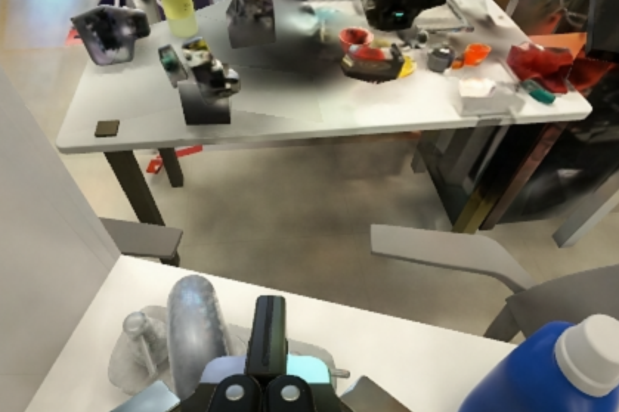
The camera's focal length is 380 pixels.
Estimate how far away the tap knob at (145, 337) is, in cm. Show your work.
Physical size ≈ 3.2 cm
Opposite edges: (143, 313), (148, 370)
Size in the image = √((148 - 143)² + (370 - 313)²) = 57 px
Distance from the camera = focal length × physical size / size in the image = 380 × 3.2 / 57 = 21.3 cm
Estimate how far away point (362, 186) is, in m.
1.507
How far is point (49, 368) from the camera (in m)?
0.270
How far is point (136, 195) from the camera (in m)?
0.962
